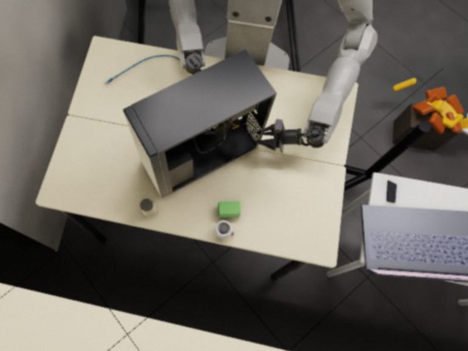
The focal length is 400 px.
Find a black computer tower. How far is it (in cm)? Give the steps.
Location: (169, 120)
Endpoints: (139, 155), (271, 85)
Size in pixels = √((271 - 139)² + (155 - 85)²) = 149 px
Physical size ≈ 47.3 cm
Depth = focal length × physical size / size in pixels = 400 × 47.3 / 149 = 127.0 cm
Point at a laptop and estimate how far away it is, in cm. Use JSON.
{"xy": [426, 232], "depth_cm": 164.9}
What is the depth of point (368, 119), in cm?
252.6
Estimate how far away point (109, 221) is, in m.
2.36
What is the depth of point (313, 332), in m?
2.12
